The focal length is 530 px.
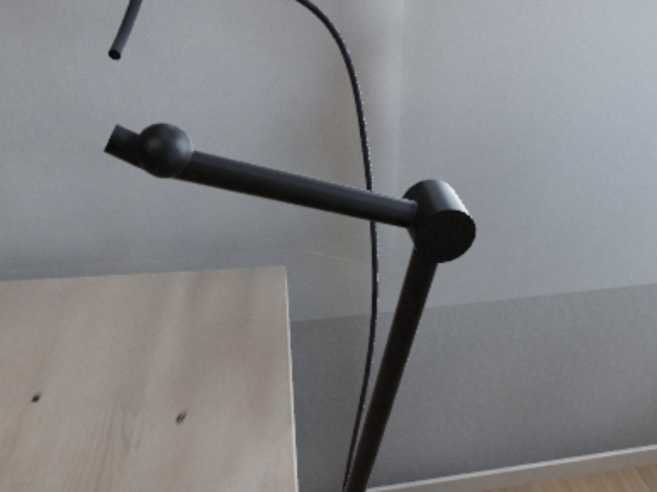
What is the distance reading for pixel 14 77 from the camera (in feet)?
2.07

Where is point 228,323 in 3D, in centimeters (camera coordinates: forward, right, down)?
(65.8, -11.8, 9.4)

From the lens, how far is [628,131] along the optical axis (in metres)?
0.73

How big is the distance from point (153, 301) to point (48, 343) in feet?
0.40

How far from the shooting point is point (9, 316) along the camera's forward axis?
0.69 m

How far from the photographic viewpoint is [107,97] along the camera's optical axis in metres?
0.65

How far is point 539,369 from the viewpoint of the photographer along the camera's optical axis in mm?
1007

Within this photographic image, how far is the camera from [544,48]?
65.7 cm

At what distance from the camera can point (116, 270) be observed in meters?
0.79

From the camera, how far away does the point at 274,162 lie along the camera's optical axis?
0.71m

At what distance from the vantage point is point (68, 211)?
72.9 centimetres

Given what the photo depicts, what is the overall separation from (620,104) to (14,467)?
0.83m

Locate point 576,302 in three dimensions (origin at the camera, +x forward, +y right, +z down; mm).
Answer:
(916, 451, 103)

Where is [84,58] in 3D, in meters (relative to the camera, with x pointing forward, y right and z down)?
(0.625, -0.271, -0.211)

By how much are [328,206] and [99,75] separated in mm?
548

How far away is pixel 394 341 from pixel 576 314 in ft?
2.70

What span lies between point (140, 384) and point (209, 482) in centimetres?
15.2
